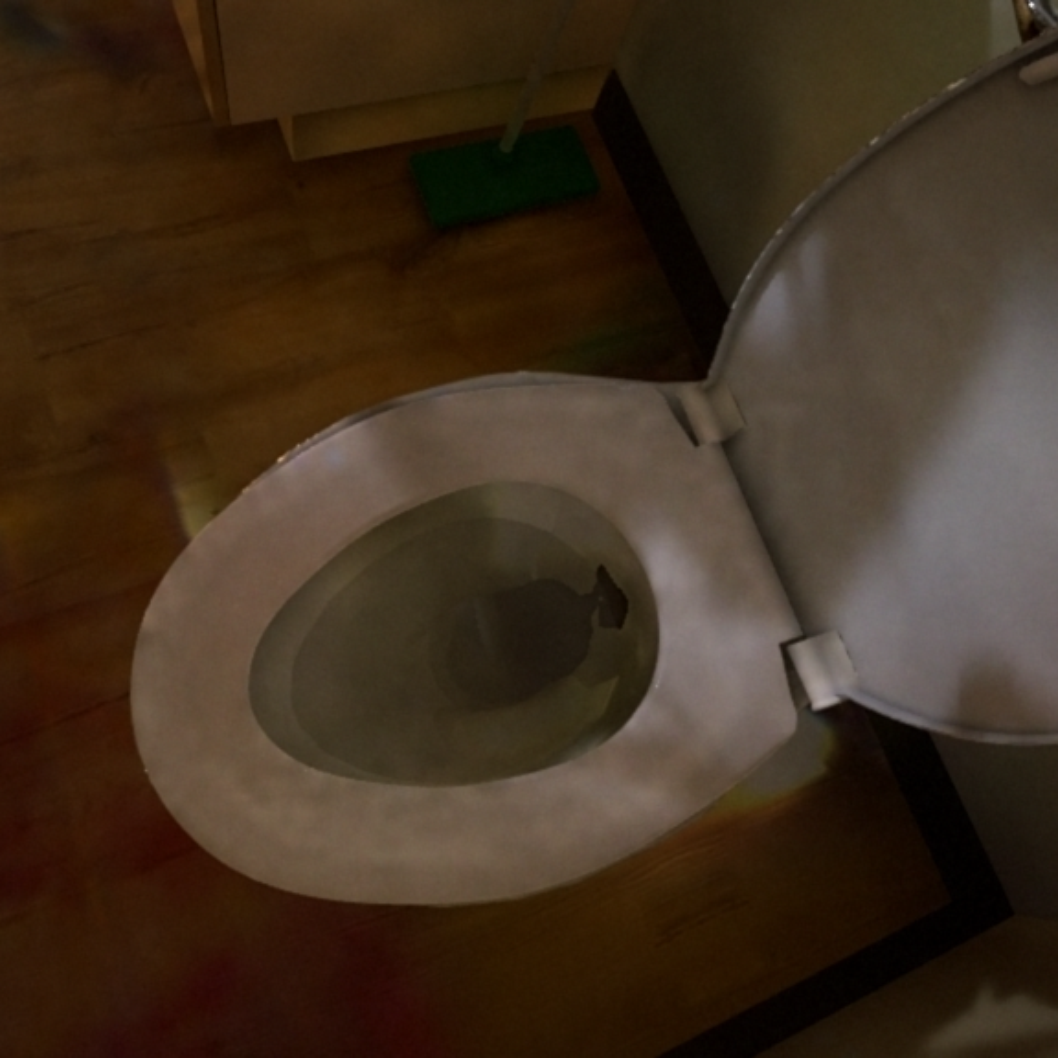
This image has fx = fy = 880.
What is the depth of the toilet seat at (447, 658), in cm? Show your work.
Real span ≈ 44.3 cm
Edge pixels: (154, 786), (755, 525)
Span in the image = √((755 - 154)² + (786 - 525)²) = 655 px
Depth = focal length · real span / span in the image = 880 · 44.3 / 655 = 59.5 cm
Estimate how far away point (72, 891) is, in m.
0.878
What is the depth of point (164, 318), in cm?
107.2
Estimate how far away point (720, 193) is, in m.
1.076
